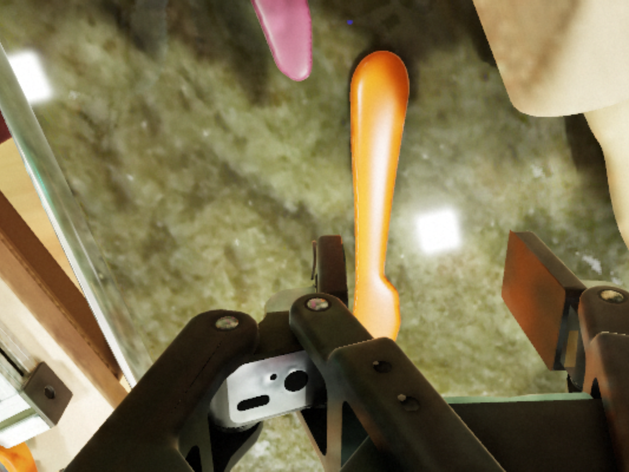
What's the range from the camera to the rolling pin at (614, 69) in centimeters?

Approx. 16.4 cm

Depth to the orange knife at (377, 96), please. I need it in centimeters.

Approx. 22.1 cm

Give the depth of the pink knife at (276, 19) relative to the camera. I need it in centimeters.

Approx. 21.4 cm

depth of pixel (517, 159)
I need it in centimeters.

Approx. 24.0 cm

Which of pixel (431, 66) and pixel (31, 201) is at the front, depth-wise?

Pixel (431, 66)

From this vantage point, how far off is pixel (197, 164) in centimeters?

Approx. 23.9 cm

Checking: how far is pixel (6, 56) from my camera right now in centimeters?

Approx. 22.1 cm

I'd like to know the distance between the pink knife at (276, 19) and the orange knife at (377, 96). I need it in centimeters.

Approx. 4.6 cm

